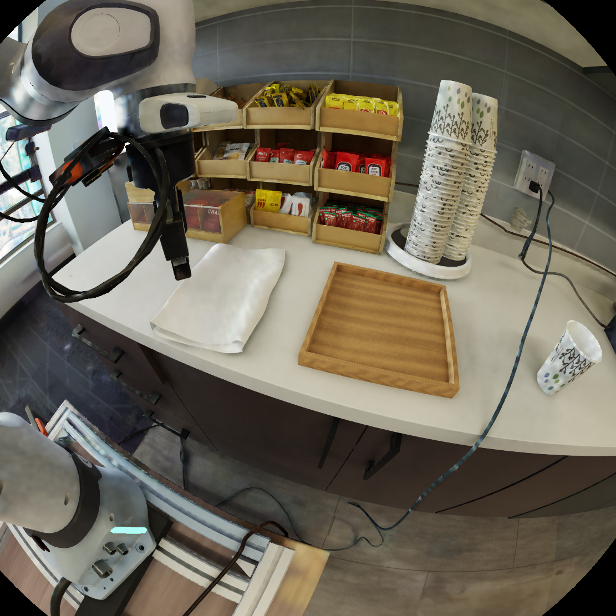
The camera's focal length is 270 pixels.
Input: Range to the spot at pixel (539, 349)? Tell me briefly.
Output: 41 centimetres, roughly.
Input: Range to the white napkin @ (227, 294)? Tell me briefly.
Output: 48 centimetres, roughly.
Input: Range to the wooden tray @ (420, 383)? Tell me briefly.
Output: 33 centimetres, roughly.
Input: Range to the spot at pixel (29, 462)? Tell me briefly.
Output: 11 centimetres, roughly.
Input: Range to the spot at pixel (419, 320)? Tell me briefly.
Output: 44 centimetres, roughly.
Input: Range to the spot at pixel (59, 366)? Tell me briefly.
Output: 123 centimetres, roughly.
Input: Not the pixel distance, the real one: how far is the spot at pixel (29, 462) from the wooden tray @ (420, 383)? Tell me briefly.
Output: 44 centimetres
